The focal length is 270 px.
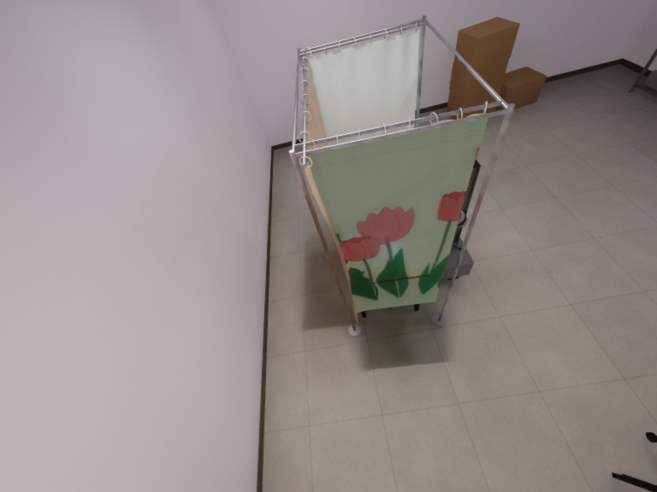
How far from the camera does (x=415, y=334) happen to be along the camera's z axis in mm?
2458

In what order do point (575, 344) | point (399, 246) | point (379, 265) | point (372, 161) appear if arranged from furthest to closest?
point (575, 344)
point (379, 265)
point (399, 246)
point (372, 161)

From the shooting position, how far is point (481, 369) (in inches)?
86.35

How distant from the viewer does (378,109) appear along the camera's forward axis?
6.450 ft

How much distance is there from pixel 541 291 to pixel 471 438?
143.5 cm

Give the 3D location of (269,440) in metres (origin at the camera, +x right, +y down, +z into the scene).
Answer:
(-0.478, 1.588, 2.192)

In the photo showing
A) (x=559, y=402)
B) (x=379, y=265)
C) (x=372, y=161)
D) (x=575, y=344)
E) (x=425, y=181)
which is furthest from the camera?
(x=575, y=344)

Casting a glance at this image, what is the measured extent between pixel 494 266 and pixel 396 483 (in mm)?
2042

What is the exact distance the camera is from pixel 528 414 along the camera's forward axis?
1967 millimetres

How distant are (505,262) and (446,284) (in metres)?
0.639

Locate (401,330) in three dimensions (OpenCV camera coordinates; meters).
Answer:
(0.682, 0.786, 2.504)

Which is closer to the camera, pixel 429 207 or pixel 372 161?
pixel 372 161

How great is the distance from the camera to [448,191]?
1.322 metres

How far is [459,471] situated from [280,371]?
1.550 metres

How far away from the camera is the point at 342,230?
1477mm

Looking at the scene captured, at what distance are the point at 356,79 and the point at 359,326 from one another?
2060 mm

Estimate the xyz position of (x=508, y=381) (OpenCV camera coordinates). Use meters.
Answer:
(1.414, 1.065, 2.109)

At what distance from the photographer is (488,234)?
2.926 meters

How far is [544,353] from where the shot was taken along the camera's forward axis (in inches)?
85.56

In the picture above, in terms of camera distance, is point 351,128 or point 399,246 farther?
point 351,128

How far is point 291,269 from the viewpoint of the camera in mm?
3170

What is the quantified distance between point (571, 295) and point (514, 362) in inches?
33.88

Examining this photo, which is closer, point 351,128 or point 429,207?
point 429,207
